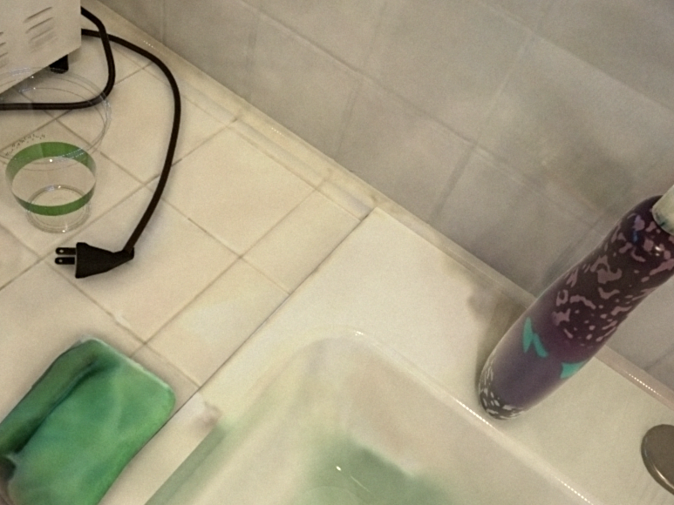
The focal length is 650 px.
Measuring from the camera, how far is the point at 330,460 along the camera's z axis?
637 mm

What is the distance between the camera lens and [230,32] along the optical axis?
0.604m

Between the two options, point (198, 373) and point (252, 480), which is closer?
point (198, 373)

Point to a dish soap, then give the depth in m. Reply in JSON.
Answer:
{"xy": [665, 219], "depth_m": 0.367}

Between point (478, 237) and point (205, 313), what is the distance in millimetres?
246

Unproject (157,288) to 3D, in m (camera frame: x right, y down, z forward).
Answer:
(-0.144, 0.029, 0.518)

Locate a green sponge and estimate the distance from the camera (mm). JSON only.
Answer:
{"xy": [102, 419], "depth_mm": 434}

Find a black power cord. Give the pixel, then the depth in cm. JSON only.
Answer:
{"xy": [94, 262], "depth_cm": 49.7}

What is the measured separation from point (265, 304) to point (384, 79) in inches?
8.18

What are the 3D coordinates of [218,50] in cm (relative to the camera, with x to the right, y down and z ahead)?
(-11.4, -19.5, 62.7)

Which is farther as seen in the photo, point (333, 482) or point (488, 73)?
point (333, 482)

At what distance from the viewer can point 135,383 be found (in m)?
0.456

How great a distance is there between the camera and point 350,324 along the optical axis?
53.8 cm

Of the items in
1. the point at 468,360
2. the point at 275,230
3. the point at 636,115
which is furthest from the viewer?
the point at 275,230

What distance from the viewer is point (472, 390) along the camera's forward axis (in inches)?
20.77

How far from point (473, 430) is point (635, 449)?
13.3 cm

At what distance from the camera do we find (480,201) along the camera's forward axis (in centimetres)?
55.4

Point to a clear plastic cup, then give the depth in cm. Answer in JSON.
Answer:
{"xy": [33, 157], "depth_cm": 52.3}

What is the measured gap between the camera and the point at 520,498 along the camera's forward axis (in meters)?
0.536

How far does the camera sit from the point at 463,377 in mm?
533

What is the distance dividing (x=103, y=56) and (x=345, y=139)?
10.62 inches
